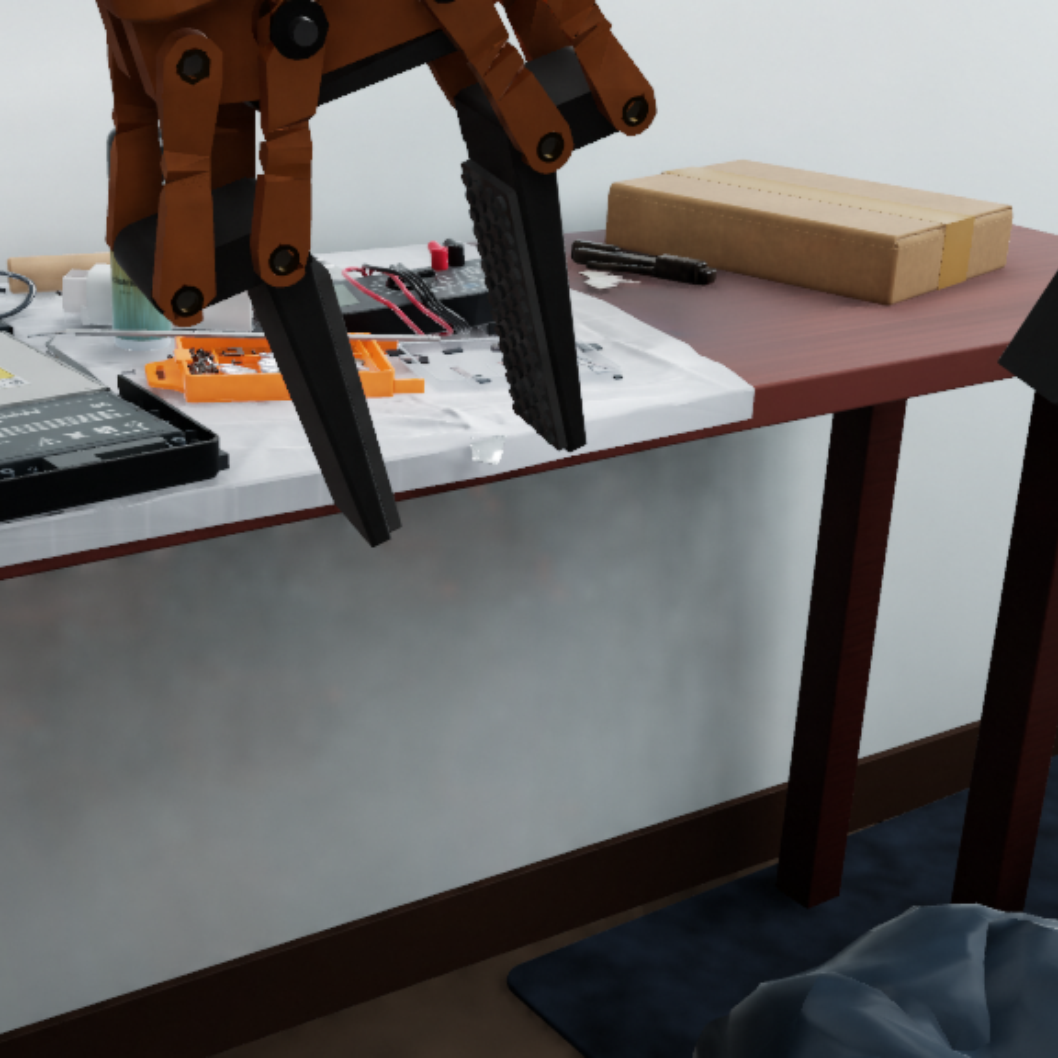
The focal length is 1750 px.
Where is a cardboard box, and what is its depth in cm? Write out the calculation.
Location: (829, 232)
Edge pixels: (608, 196), (1004, 264)
Apparent size = sqrt((1004 - 608)^2 + (264 - 196)^2) = 402 px
Actual size ≈ 32.0 cm
Depth = focal length * actual size / apparent size = 1750 * 32.0 / 402 = 139.3 cm
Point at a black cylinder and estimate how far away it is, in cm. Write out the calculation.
Location: (612, 261)
Edge pixels: (571, 252), (716, 276)
Apparent size = sqrt((716 - 571)^2 + (276 - 252)^2) = 147 px
Actual size ≈ 11.6 cm
Depth = focal length * actual size / apparent size = 1750 * 11.6 / 147 = 138.1 cm
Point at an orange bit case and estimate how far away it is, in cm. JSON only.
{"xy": [232, 379], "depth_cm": 97.5}
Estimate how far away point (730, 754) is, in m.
1.87
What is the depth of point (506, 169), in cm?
33.8
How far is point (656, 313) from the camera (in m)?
1.22
